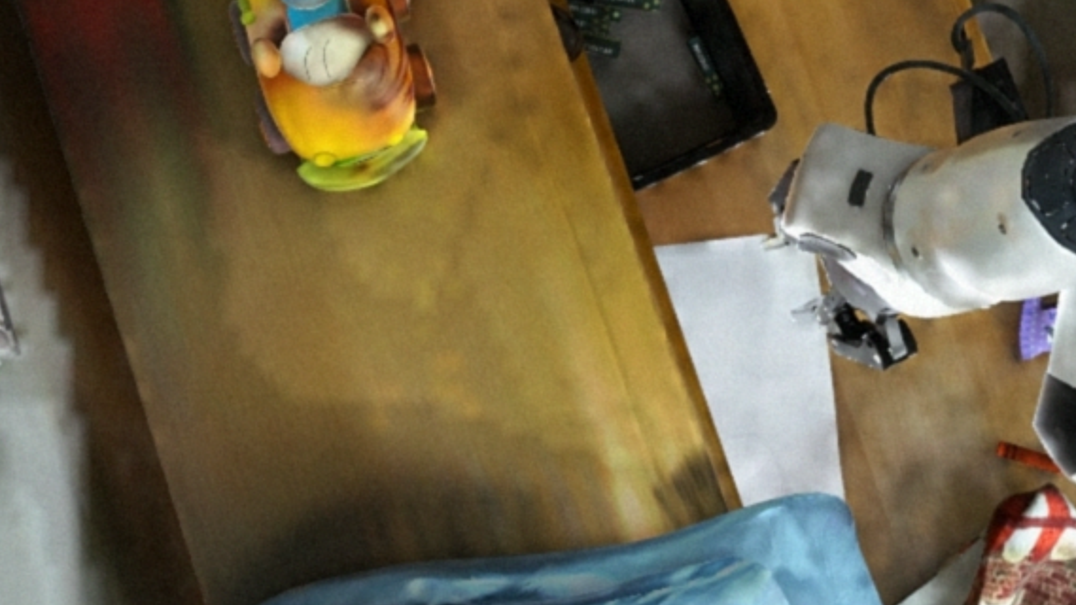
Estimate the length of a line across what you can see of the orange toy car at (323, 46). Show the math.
True span: about 6.9 cm
Opposite edges: (255, 66), (398, 25)
Apparent span = sqrt((398 - 255)^2 + (66 - 25)^2) = 149 px
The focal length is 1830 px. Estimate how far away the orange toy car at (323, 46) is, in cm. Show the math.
Distance from the camera = focal length * true span / apparent span = 1830 * 6.9 / 149 = 84.7 cm
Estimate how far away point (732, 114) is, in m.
1.326
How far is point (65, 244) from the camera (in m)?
1.006
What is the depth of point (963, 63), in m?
1.058
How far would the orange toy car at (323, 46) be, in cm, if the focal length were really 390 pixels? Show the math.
Distance from the camera = focal length * true span / apparent span = 390 * 6.9 / 149 = 18.1 cm
